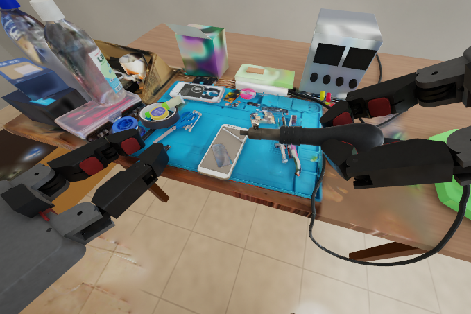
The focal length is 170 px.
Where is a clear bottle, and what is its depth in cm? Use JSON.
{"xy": [78, 55], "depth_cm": 31.9}
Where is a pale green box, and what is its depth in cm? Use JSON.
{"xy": [263, 75], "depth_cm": 50.8}
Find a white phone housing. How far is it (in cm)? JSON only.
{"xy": [203, 96], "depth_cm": 48.9}
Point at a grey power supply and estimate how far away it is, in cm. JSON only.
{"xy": [355, 39], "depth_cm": 39.2}
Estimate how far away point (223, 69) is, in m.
0.570
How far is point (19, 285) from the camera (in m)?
0.184
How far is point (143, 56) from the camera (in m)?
0.452
